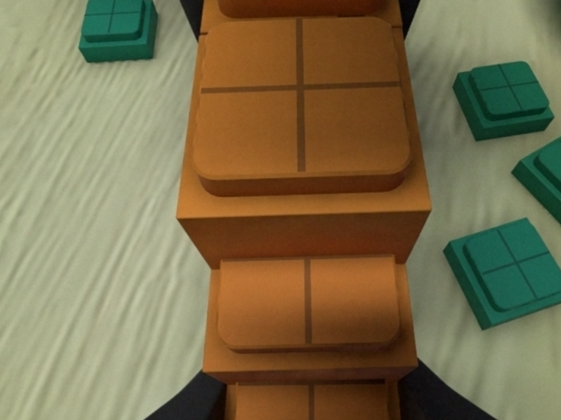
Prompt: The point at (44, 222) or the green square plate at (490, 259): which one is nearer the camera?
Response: green square plate at (490, 259)

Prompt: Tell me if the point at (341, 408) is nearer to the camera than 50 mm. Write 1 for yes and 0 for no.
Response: 0

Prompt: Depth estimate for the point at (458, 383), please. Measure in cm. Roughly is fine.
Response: 14

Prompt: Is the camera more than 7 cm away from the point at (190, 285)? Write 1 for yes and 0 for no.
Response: 1

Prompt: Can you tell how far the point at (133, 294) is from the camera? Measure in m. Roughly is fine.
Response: 0.16

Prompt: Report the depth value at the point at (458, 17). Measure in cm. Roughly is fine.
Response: 22

